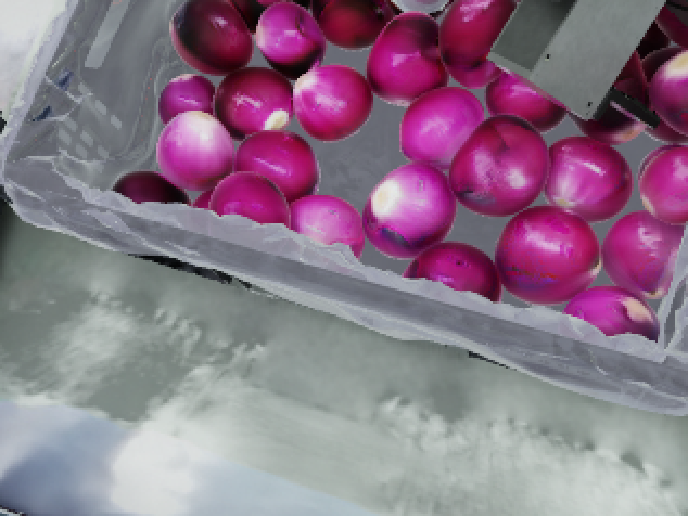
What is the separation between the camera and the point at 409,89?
2.890ft

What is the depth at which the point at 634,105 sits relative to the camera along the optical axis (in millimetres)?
710

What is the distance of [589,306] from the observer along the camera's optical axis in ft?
2.53

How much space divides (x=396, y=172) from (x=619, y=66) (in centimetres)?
24.7

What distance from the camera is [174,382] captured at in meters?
0.91

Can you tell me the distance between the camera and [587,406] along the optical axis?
82.9 cm

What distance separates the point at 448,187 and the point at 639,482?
0.30 metres

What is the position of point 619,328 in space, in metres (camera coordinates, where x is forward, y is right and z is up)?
(0.753, 0.219, -0.055)

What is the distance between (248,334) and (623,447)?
1.164 feet

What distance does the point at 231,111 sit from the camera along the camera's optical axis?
90.2cm

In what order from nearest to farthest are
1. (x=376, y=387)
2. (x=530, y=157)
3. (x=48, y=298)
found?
(x=530, y=157), (x=376, y=387), (x=48, y=298)

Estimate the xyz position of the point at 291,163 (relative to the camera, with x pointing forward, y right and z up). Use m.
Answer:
(0.872, -0.049, 0.089)

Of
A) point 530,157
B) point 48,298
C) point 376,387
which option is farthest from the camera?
point 48,298

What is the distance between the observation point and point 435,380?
33.84 inches

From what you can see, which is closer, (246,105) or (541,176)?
(541,176)

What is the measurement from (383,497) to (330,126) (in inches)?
13.64

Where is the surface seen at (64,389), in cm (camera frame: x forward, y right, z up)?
(92.4, -28.0, -13.1)

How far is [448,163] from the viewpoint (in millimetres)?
863

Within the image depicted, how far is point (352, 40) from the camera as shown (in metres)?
0.92

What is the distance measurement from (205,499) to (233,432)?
6.5 cm

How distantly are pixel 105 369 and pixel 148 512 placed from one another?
0.484 ft

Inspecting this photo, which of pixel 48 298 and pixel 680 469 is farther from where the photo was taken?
pixel 48 298
